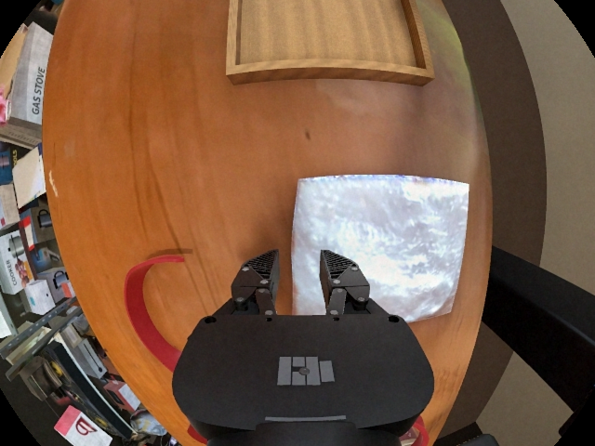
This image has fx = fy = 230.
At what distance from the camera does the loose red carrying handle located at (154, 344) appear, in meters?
0.220 m.
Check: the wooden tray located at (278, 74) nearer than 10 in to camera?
Yes.
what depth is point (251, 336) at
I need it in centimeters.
6.9 cm.
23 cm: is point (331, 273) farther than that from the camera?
No.
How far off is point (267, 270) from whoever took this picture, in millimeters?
158 mm.
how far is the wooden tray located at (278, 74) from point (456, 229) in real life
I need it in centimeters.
22.3 cm.
